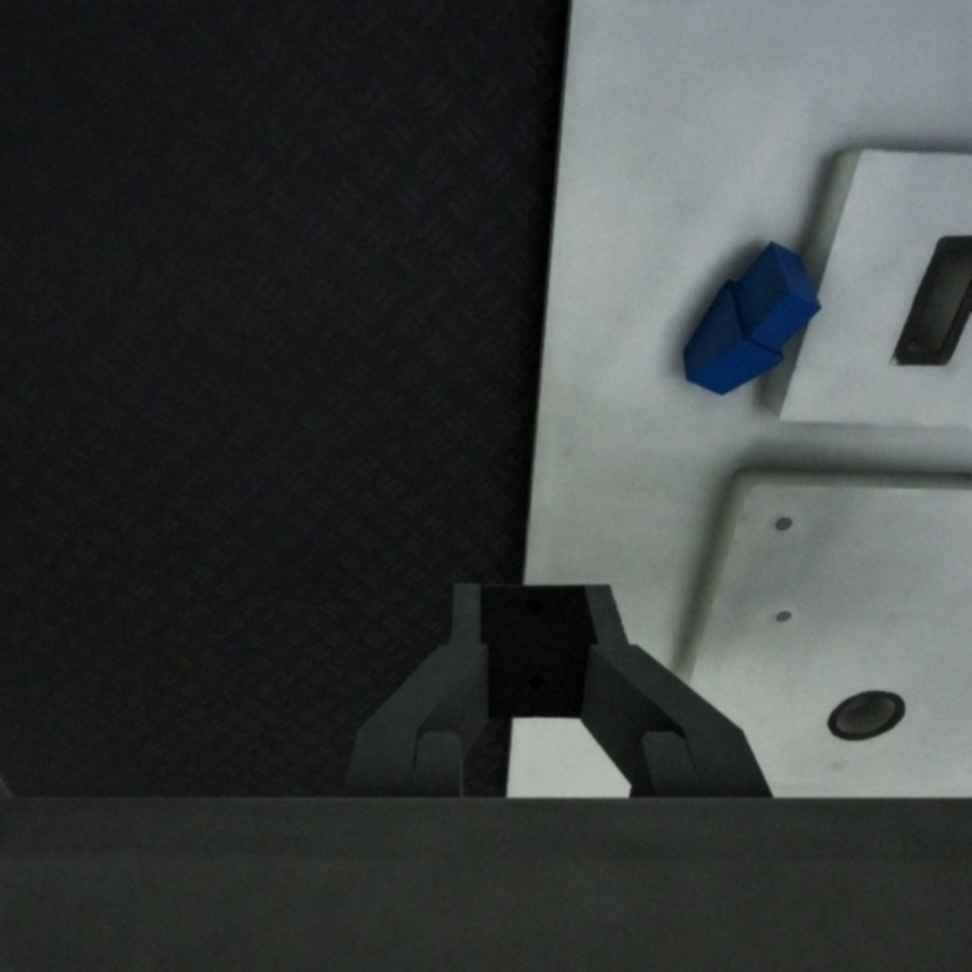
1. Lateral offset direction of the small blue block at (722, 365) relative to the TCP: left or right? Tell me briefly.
Right for the small blue block at (722, 365).
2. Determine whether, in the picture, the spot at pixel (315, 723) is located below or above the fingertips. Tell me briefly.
In the picture, the spot at pixel (315, 723) is below the fingertips.
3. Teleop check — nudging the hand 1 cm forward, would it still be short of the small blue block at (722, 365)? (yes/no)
yes
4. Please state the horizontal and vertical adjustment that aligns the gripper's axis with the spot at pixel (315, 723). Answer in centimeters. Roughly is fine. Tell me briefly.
Move 7 cm left and 9 cm down.
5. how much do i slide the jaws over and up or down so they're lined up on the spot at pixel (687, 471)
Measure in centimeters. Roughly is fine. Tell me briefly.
About 4 cm right and 1 cm up.
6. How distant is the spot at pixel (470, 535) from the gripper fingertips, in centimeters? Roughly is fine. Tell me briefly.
About 5 cm from the spot at pixel (470, 535).
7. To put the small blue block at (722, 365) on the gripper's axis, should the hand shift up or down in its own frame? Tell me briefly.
It's up.
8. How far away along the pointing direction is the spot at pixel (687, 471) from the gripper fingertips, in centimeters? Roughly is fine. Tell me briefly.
4 cm more.
